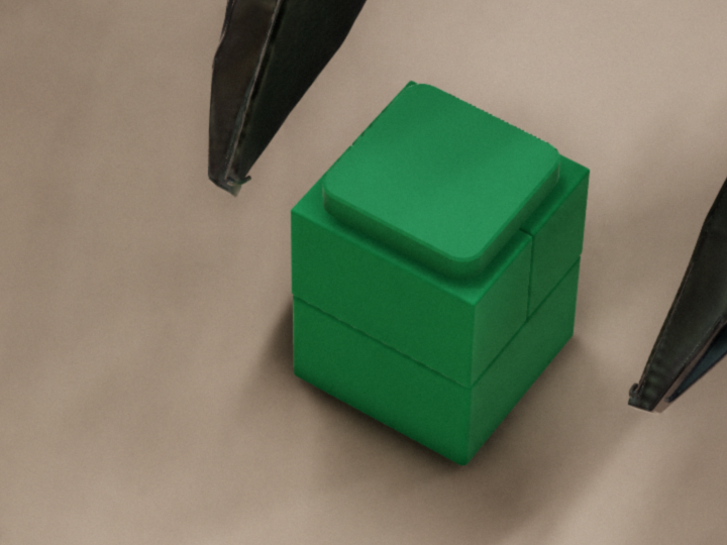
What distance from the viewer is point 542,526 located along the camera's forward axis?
19.07 inches

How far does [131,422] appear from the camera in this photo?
496 mm

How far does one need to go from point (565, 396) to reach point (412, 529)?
0.035 m

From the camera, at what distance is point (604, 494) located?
1.602 ft

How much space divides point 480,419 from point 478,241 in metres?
0.035

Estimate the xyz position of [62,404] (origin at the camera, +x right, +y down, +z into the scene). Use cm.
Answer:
(-4.6, 2.0, 49.8)

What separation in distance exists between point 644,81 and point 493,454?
82 mm

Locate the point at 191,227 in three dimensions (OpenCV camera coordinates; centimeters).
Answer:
(-2.7, -0.7, 52.1)

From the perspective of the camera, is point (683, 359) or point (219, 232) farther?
point (219, 232)

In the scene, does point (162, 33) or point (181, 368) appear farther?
point (162, 33)

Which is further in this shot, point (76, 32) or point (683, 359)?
point (76, 32)

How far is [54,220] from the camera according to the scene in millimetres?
522

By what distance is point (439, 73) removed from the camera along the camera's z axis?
54.4 cm

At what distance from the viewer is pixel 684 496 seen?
48.8cm

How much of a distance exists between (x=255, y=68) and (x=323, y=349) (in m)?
0.045

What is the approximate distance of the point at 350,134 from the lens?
0.535 m

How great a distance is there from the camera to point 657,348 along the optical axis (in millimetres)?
458
